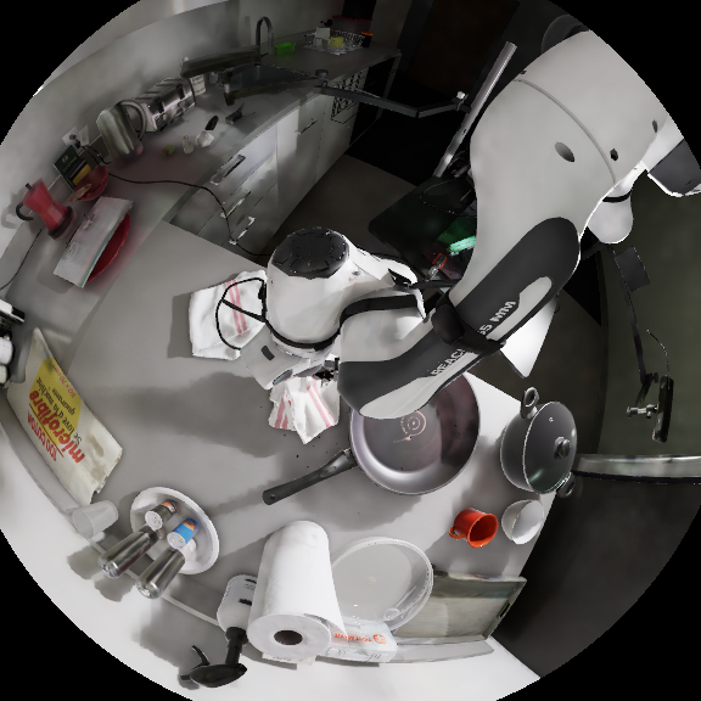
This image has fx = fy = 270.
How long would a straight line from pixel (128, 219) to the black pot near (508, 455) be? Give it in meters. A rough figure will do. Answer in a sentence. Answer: It comes to 1.23 m.
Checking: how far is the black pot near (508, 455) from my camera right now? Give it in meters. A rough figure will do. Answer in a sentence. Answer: I'd estimate 0.57 m.
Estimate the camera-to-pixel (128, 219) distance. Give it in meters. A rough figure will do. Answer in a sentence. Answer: That's 0.54 m.
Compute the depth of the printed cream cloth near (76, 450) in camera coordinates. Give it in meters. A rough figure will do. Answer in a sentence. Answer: It's about 0.40 m away.
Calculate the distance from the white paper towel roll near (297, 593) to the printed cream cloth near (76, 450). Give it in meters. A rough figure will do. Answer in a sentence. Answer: They're about 0.63 m apart.
